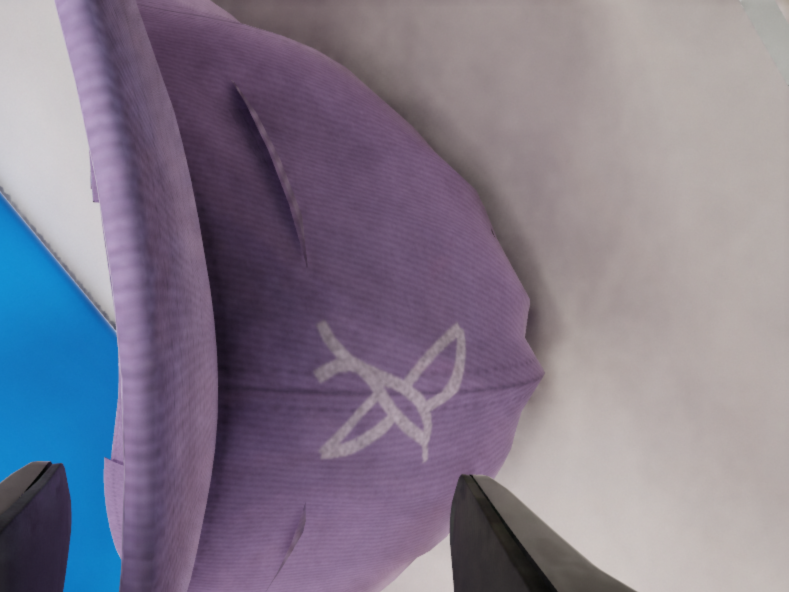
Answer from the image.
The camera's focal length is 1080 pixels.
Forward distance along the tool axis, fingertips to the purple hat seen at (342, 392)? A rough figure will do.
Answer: Approx. 4 centimetres
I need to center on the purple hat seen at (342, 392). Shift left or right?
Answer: Right
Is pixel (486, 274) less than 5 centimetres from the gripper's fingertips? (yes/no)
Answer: No
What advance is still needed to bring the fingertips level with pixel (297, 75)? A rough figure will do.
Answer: Approx. 10 centimetres
